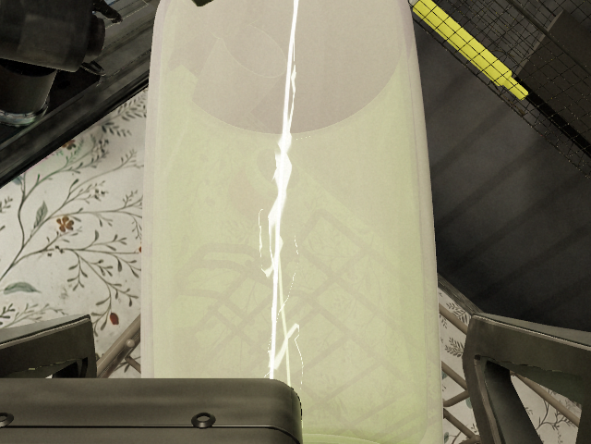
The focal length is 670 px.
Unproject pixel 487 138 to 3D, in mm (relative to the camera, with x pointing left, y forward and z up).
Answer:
(-220, 774, 96)

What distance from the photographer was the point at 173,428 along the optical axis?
7.7 centimetres

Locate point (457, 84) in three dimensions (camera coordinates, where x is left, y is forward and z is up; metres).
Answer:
(-0.182, 0.754, 0.154)

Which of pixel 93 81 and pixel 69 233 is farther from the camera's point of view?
pixel 93 81

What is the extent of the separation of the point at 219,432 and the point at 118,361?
0.328 metres

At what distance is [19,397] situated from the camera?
8.2 cm

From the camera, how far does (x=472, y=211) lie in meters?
0.834

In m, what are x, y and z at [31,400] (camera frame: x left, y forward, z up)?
(0.033, 0.082, -0.022)

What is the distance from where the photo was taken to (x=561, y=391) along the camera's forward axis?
0.118m

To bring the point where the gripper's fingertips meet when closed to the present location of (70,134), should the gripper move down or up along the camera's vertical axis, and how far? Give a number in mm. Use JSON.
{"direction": "up", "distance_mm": 117}

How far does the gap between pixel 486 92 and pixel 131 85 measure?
1.299 feet

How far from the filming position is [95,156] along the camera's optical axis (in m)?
0.641

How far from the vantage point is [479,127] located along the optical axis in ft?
2.527

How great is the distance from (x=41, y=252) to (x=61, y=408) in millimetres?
508

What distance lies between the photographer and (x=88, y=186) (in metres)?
0.617

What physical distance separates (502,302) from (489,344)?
30.91 inches

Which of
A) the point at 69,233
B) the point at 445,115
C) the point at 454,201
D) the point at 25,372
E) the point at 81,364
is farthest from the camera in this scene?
the point at 454,201

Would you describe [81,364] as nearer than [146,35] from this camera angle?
Yes

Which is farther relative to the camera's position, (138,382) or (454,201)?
(454,201)

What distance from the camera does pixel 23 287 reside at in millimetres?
529

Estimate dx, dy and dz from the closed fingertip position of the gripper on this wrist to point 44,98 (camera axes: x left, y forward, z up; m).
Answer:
(0.219, 0.415, 0.139)

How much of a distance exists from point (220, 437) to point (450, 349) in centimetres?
72.1

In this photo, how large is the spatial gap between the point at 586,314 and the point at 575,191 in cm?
18.4

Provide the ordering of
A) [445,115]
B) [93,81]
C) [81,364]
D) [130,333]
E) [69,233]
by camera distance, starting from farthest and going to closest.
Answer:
[445,115]
[93,81]
[69,233]
[130,333]
[81,364]

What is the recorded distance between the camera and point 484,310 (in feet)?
3.002

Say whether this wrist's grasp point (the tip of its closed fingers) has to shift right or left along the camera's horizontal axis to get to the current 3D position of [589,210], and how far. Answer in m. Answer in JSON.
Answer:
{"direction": "right", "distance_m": 0.339}

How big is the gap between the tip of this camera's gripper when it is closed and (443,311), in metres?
0.260
